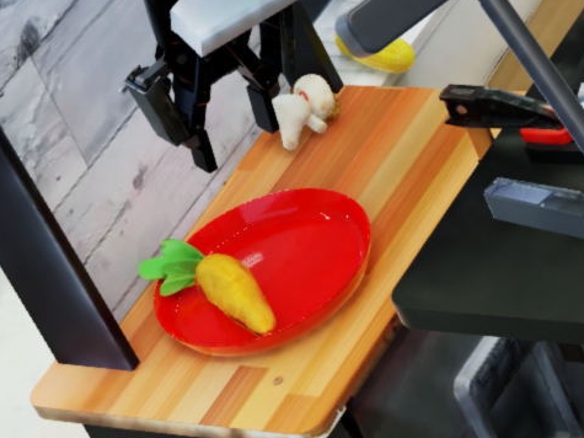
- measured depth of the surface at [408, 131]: 2.66 m.
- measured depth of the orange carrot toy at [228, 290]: 2.52 m.
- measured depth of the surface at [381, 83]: 2.73 m.
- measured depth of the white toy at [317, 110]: 2.70 m.
